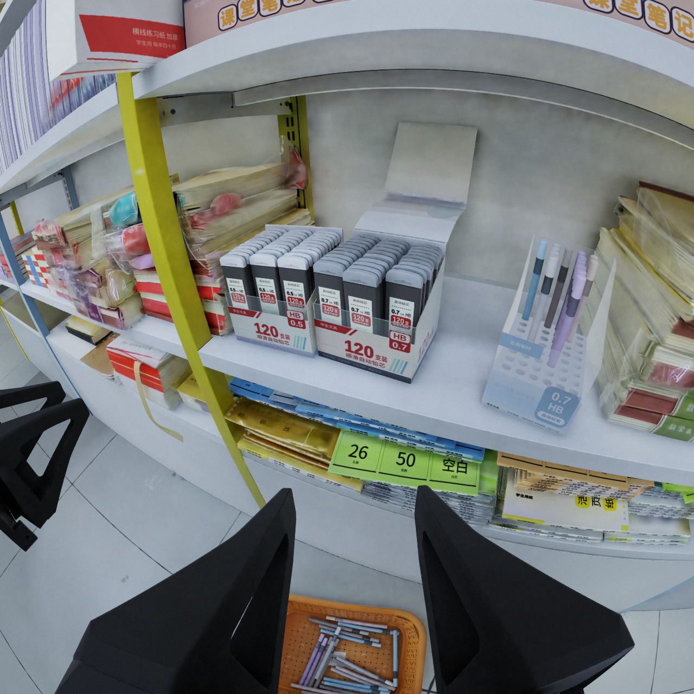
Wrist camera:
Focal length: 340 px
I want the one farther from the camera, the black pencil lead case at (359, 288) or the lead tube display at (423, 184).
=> The lead tube display
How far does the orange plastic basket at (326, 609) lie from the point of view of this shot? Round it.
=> 0.55 m
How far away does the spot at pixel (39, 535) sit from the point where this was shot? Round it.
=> 0.65 m
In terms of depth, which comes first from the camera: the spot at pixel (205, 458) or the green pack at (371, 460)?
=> The green pack at (371, 460)
